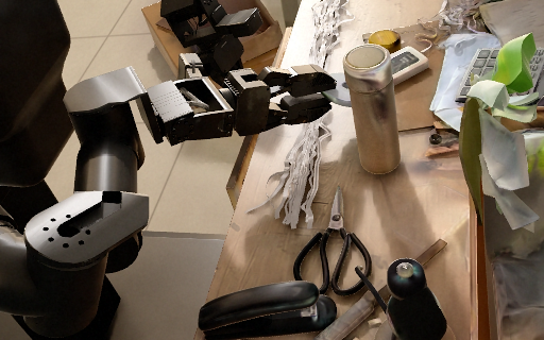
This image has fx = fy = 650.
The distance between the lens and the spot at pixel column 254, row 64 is 95.2 in.
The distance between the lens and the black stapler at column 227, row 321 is 30.8 in.
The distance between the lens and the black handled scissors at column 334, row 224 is 35.5 in.
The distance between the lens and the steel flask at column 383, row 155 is 36.6 in.
